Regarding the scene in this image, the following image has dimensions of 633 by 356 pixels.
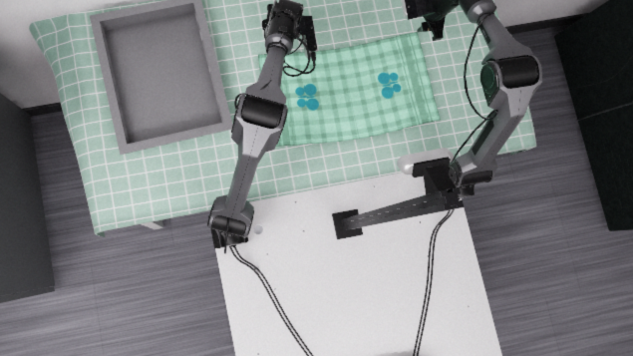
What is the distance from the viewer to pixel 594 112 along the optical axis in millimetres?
2225

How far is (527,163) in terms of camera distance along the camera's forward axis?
2284 millimetres

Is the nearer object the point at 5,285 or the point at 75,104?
the point at 75,104

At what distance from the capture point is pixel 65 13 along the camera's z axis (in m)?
1.26

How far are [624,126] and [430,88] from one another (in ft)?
3.68

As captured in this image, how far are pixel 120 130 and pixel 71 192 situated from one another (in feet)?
2.89

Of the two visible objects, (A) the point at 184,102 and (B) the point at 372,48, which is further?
(B) the point at 372,48

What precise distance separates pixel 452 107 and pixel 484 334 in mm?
619

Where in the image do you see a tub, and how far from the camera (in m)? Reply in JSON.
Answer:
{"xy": [172, 91], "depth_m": 1.273}

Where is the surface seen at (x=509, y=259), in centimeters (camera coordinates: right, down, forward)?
(81.3, 34.9, 219.6)

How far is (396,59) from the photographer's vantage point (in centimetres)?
141.0

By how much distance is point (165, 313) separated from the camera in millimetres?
1880

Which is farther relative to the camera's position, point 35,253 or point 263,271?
point 35,253

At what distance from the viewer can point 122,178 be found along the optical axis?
1.22 metres

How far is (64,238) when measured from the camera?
184.5 cm

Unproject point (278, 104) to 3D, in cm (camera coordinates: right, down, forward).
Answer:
(-7.5, -14.3, 93.8)

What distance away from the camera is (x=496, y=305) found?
2.15m

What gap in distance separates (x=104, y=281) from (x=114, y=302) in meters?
0.09
